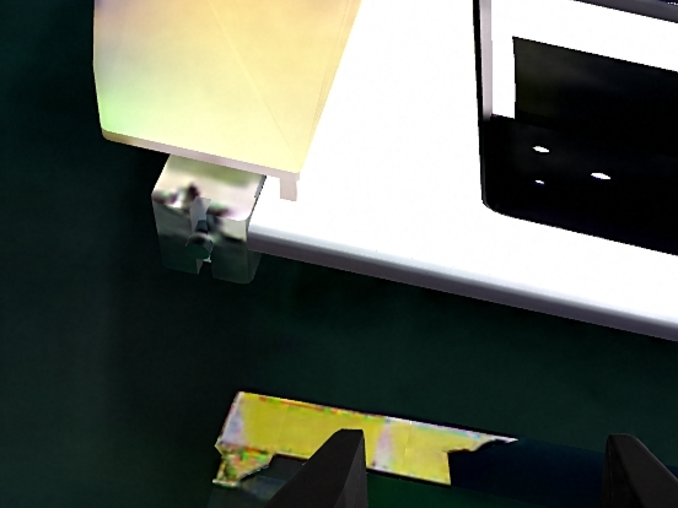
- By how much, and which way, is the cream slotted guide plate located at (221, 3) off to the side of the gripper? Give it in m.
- From here, 0.090 m to the left.
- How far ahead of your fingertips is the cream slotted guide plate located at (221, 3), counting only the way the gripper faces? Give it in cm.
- 25.5 cm more.
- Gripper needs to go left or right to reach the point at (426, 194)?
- I'd say left.
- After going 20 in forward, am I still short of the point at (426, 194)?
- No
